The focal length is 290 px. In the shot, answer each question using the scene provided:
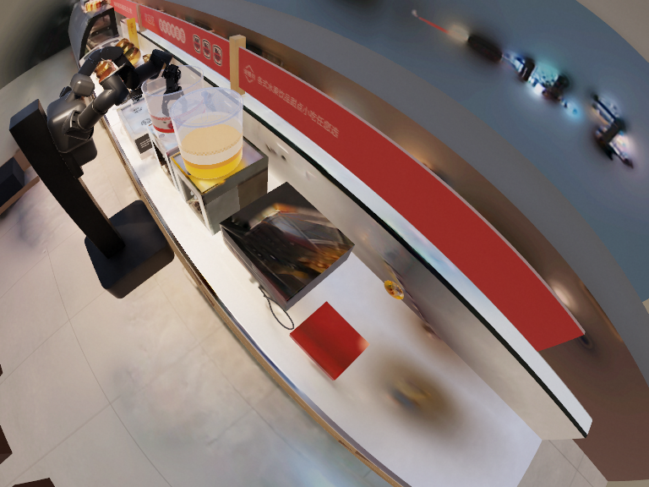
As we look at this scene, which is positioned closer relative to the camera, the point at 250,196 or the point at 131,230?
the point at 250,196

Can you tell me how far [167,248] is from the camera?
74.10 inches

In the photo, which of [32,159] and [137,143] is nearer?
[32,159]

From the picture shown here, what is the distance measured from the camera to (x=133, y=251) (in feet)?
5.768

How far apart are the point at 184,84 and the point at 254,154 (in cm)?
58.6

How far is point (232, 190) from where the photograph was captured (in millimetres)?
1217

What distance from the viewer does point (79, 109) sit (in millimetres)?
856

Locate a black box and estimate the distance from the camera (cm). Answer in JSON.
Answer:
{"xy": [285, 230], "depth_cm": 120.7}

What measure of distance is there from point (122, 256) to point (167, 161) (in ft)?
3.268

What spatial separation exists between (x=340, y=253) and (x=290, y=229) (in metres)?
0.238

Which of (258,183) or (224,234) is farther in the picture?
(258,183)

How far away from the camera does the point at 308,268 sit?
1138 millimetres

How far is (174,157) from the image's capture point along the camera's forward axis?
45.87 inches

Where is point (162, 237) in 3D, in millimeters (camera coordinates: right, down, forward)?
(-1185, -46, 1860)

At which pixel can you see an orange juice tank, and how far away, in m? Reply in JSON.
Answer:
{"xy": [209, 156], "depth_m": 1.014}

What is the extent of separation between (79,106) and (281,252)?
118.7 cm

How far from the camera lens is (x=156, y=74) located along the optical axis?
952mm

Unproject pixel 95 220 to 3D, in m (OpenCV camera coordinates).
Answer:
(-1.443, -0.147, 1.393)

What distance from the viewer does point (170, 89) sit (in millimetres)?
1020
